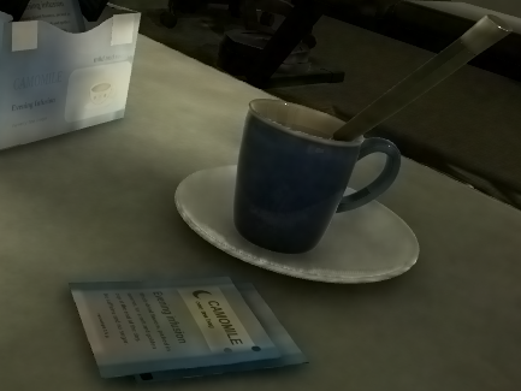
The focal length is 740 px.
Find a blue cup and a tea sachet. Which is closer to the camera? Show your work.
Blue cup: at (282, 185), depth: about 37.2 cm
Tea sachet: at (183, 315), depth: about 32.6 cm
Comparison: 32.6 < 37.2
Closer: tea sachet
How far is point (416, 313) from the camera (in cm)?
37.8
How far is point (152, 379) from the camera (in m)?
0.289
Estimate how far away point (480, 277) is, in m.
0.428
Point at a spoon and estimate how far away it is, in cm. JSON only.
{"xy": [468, 46], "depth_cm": 31.8}
